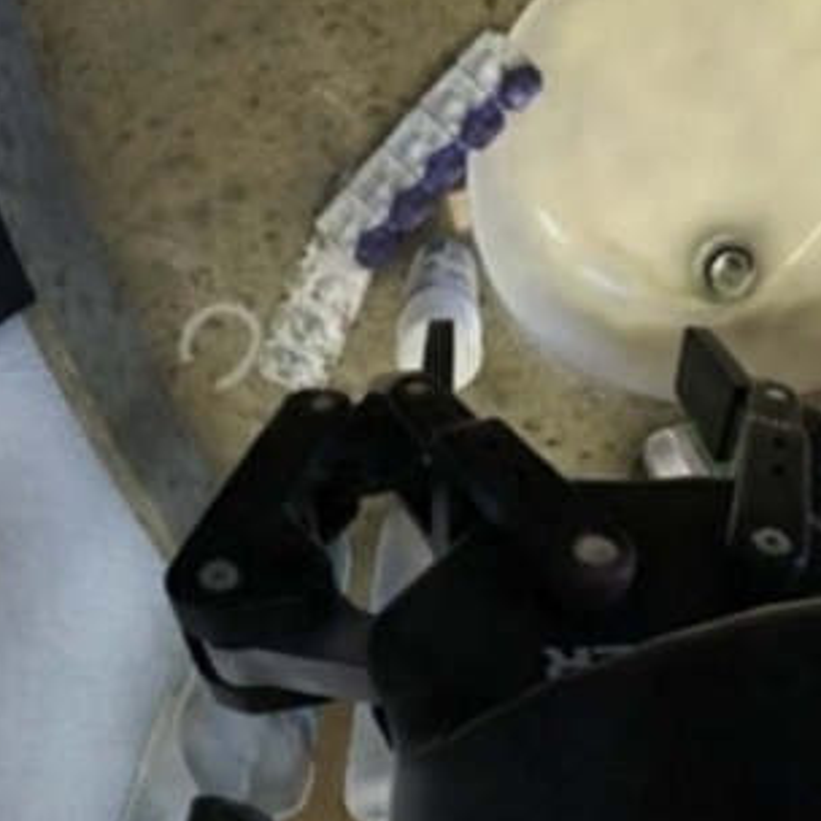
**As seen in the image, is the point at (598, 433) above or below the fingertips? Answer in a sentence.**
In the image, the point at (598, 433) is below the fingertips.

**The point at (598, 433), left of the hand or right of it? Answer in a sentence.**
The point at (598, 433) lies to the gripper's right.

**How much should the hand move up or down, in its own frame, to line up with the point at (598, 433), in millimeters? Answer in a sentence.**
For the arm to point straight at the point at (598, 433), its up/down shift in the gripper's frame is 146 millimeters down.

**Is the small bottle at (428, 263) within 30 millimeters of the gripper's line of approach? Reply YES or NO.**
NO

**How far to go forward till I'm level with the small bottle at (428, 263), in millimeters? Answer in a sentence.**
Looking down the gripper's axis, the fingertips are behind the small bottle at (428, 263) by 134 millimeters.

